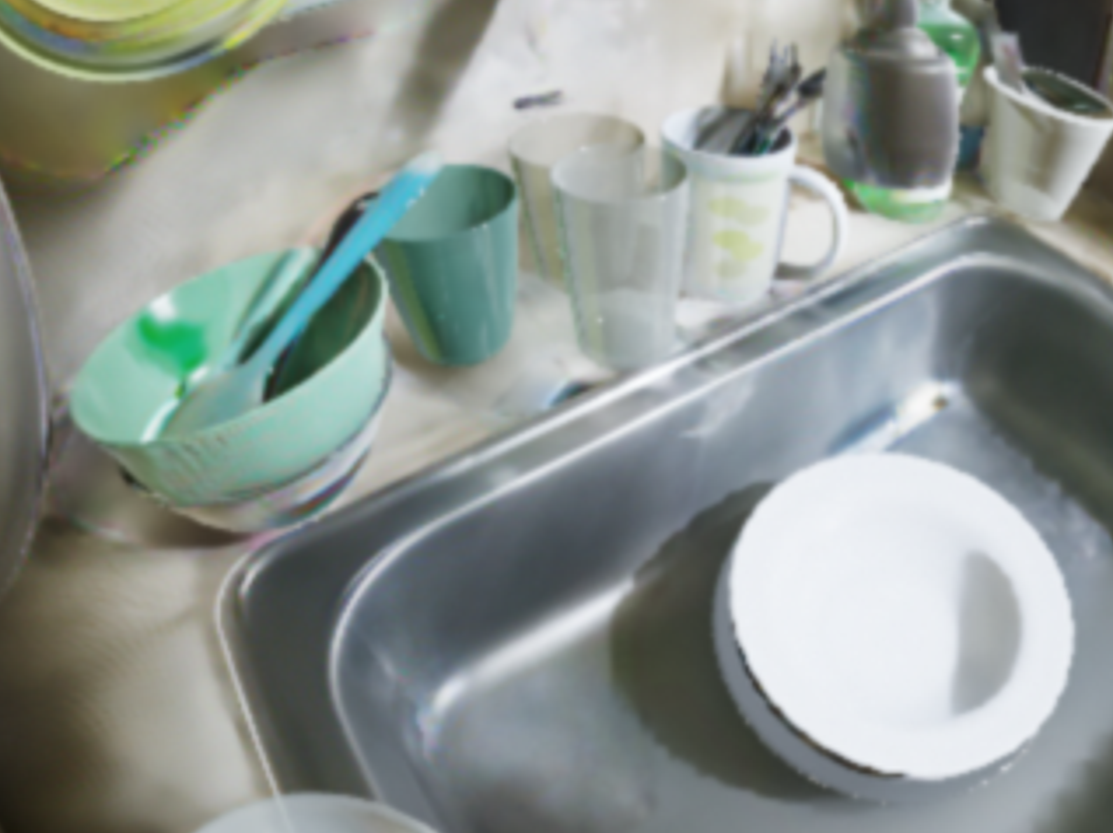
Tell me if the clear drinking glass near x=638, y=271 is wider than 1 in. Yes.
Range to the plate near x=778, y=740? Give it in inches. 13.3
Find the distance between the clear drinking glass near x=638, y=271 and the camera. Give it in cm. 35.4
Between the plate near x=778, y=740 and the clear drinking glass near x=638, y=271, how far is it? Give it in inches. 9.7
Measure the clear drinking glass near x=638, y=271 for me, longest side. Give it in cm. 12.4
